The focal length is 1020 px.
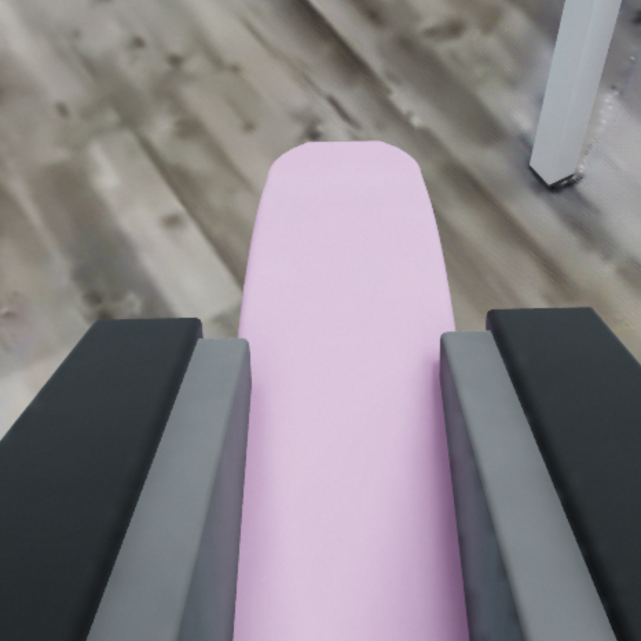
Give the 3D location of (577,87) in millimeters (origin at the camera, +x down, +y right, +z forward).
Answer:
(-309, 340, 1346)

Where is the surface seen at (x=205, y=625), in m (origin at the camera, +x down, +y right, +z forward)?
(0.012, -0.005, 0.041)

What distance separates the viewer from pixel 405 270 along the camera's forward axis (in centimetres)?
7.2

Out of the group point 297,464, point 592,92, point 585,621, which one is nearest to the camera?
point 585,621

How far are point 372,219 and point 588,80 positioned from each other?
4.434 ft

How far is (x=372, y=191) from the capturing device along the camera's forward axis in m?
0.09

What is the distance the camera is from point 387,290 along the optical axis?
0.07 m

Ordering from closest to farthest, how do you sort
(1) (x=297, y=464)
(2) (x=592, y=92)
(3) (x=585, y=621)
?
(3) (x=585, y=621), (1) (x=297, y=464), (2) (x=592, y=92)

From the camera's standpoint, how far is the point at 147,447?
0.05 meters

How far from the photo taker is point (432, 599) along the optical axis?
0.169ft

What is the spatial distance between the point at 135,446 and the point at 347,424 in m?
0.02

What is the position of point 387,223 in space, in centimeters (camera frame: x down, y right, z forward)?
(-0.8, 0.5, 7.9)

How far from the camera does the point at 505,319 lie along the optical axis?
0.199 ft

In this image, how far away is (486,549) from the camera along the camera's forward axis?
4.3cm

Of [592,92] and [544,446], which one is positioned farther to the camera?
[592,92]

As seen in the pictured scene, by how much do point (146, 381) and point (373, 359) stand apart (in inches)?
0.65

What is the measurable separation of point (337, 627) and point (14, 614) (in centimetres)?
2.0

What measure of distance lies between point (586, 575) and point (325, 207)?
0.05 m

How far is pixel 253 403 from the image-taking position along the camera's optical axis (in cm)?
6.2

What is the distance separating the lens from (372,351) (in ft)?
0.21

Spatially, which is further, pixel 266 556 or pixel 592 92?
pixel 592 92
